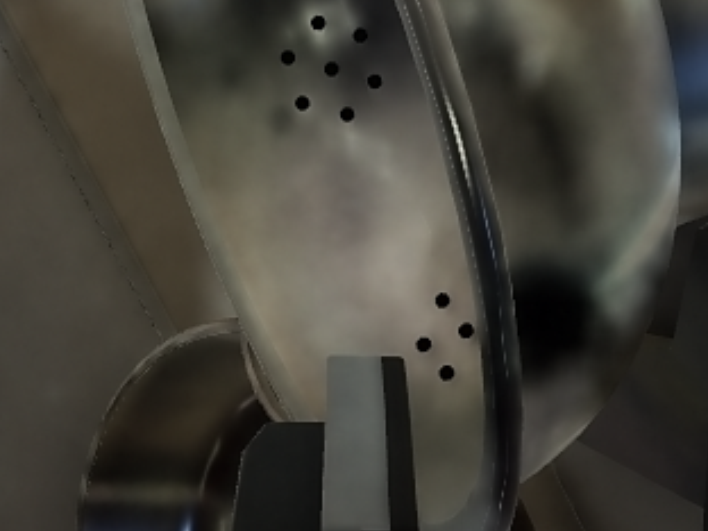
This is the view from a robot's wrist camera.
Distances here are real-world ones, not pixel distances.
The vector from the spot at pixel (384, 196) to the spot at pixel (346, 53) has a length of 0.019 m.
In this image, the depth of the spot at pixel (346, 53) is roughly 0.207 m.
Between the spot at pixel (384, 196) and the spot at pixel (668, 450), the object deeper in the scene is the spot at pixel (668, 450).
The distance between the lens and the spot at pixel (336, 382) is 0.133 m.
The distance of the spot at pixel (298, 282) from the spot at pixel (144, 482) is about 0.058 m.
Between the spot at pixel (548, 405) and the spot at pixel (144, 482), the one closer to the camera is the spot at pixel (548, 405).
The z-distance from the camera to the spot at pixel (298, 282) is 0.206 m.
